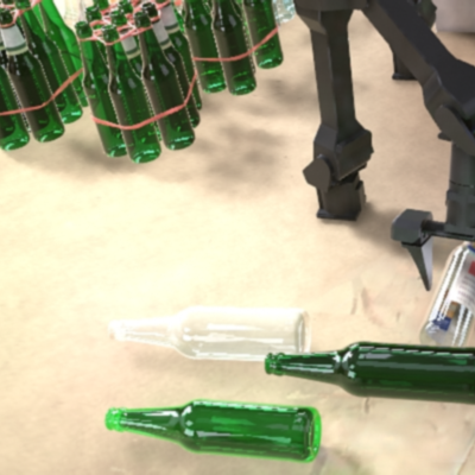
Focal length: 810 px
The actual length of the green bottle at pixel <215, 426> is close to 253 millimeters.
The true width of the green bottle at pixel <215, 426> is 59 millimeters.
